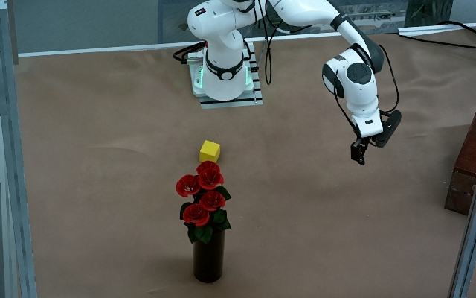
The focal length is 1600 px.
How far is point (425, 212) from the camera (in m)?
4.900
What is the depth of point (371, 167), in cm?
500.1
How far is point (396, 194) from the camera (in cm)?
493.9
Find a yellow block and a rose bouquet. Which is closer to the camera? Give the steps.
Yellow block: pixel (210, 147), depth ≈ 495.9 cm
Rose bouquet: pixel (204, 217), depth ≈ 439.3 cm
Comparison: 439.3 < 495.9
Closer to the camera: rose bouquet
